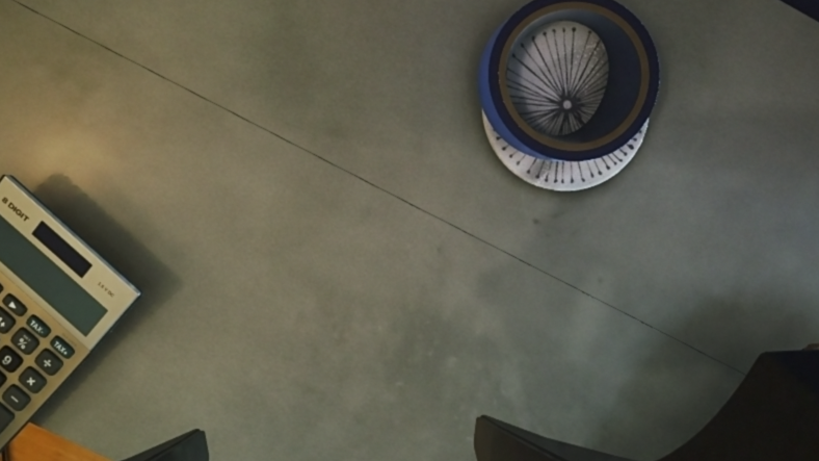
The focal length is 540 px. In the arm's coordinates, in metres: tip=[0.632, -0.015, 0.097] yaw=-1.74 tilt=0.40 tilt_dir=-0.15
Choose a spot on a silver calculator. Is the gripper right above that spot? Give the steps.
Silver calculator: at (3, 337)
Where the gripper would land: (344, 278)
Offset right in the picture ≈ -0.195 m
Offset up in the picture ≈ -0.024 m
Picture right, in the arm's axes = (cos(yaw), sin(yaw)) = (cos(-1.74), sin(-1.74)) = (-0.168, -0.986)
Picture up, in the arm's axes = (-sin(yaw), cos(yaw)) = (0.986, -0.168)
Move = offset right × picture right + offset up × picture up = -0.195 × (-0.168, -0.986) + (-0.024) × (0.986, -0.168) = (0.009, 0.196) m
Goal = tip + move = (0.632, -0.015) + (0.009, 0.196) = (0.641, 0.181) m
Distance to move = √(0.009² + 0.196²) = 0.196 m
Lined up (within 0.02 m)? 0.196 ≥ 0.02, so no
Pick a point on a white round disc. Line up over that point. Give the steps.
White round disc: at (557, 57)
Where the gripper would land: (344, 278)
Offset right in the picture ≈ 0.131 m
Offset up in the picture ≈ 0.133 m
Picture right, in the arm's axes = (cos(yaw), sin(yaw)) = (cos(-1.74), sin(-1.74)) = (-0.168, -0.986)
Picture up, in the arm's axes = (-sin(yaw), cos(yaw)) = (0.986, -0.168)
Move = offset right × picture right + offset up × picture up = 0.131 × (-0.168, -0.986) + 0.133 × (0.986, -0.168) = (0.109, -0.152) m
Goal = tip + move = (0.632, -0.015) + (0.109, -0.152) = (0.741, -0.167) m
Distance to move = √(0.109² + (-0.152)²) = 0.187 m
Lined up to begin with (within 0.02 m)? 0.187 ≥ 0.02, so no
